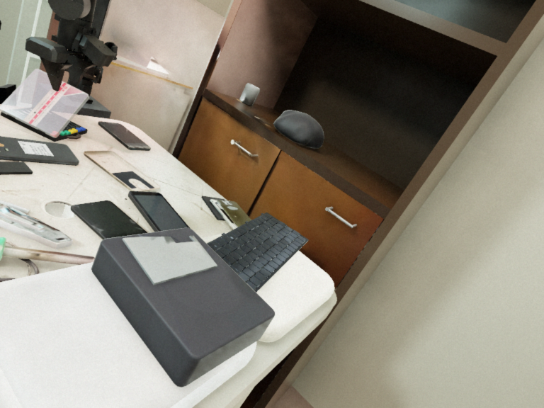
Prompt: depth of the dark grey box at pixel x=149, y=290
Answer in millimetres. Digits only.
Response: 367

Prompt: What's the extra depth of the spot at x=292, y=391 beyond the screwdriver box at pixel x=35, y=99? Answer in millimetres. Digits only.
Response: 646

Prompt: If you measured straight from the screwdriver box at pixel x=35, y=99 to the dark grey box at pixel x=149, y=290 with a ruler, what would you get? Answer in millimetres. Digits only.
Response: 600

Prompt: In this image, which is closer: the spot at x=212, y=361 or the black phone at pixel x=158, y=205?
Response: spot at x=212, y=361

Prompt: For my depth test, please say which of the spot at x=238, y=229 and the spot at x=450, y=405 is the farther object.
Response: spot at x=450, y=405

